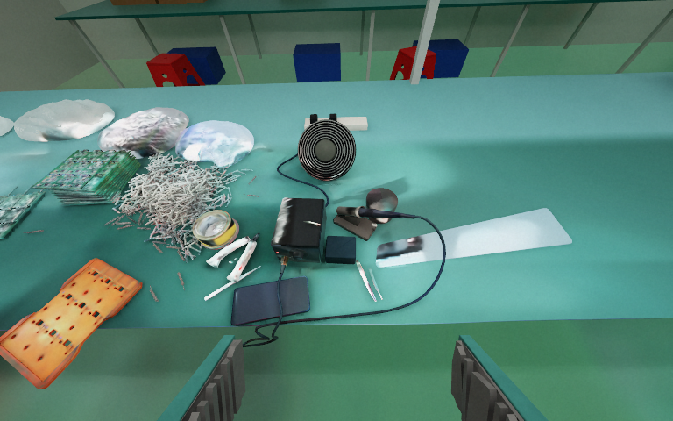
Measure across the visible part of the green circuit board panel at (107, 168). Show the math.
Actual size ≈ 17.4 cm
Edges: (88, 188), (126, 150)
Size in pixels = √((126 - 88)² + (188 - 150)²) = 54 px
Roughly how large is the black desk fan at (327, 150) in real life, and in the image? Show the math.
Actual size ≈ 18.5 cm
Edges: (327, 119), (327, 180)
Size in pixels = 180 - 119 = 61 px
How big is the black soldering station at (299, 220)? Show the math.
Actual size ≈ 16.0 cm
Edges: (295, 262), (302, 198)
Size in pixels = √((302 - 295)² + (262 - 198)²) = 64 px
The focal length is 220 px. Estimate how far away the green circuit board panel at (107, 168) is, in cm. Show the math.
Distance from the camera = focal length · actual size / size in pixels = 220 · 17.4 / 54 = 70.9 cm
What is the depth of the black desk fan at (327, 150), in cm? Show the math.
Distance from the camera = focal length · actual size / size in pixels = 220 · 18.5 / 61 = 66.7 cm
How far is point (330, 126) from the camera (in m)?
0.680
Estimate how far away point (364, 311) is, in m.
0.487
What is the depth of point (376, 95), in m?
1.097
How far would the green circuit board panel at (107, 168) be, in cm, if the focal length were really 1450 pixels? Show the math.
Distance from the camera = focal length · actual size / size in pixels = 1450 · 17.4 / 54 = 467.2 cm
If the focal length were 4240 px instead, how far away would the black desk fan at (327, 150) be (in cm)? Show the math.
Distance from the camera = focal length · actual size / size in pixels = 4240 · 18.5 / 61 = 1285.9 cm
